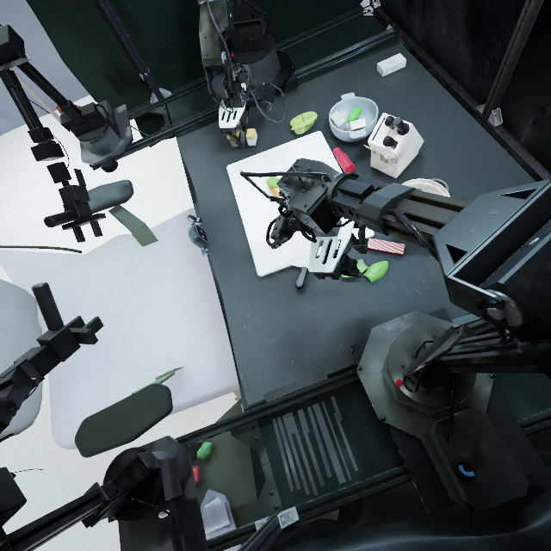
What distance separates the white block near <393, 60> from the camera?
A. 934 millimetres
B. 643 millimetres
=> A
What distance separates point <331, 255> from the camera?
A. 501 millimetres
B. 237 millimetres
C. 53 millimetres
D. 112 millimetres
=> A
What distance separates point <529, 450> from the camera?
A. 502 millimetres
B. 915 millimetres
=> A
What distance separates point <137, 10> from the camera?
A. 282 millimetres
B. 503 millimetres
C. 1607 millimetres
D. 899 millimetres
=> D
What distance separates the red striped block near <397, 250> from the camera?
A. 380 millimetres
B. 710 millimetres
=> B
